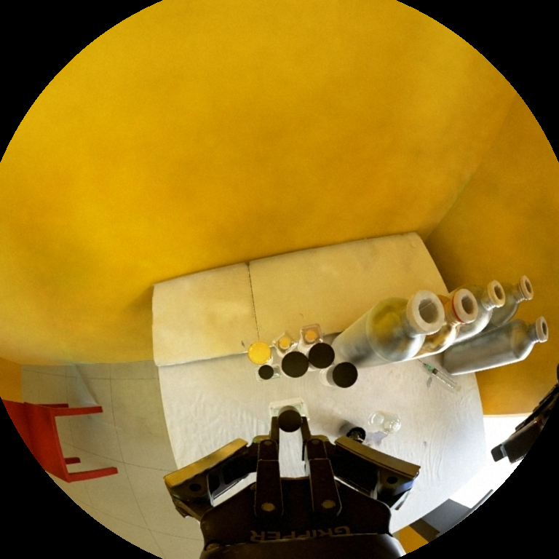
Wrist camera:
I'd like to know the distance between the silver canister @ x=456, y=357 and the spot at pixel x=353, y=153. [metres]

0.378 m

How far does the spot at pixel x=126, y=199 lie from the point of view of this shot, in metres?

0.193 m

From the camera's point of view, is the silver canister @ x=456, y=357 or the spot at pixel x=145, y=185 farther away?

the silver canister @ x=456, y=357

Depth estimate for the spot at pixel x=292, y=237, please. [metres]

0.354 m

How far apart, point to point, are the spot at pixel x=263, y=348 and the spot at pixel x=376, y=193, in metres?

0.288 m

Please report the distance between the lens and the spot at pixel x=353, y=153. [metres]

0.220 m

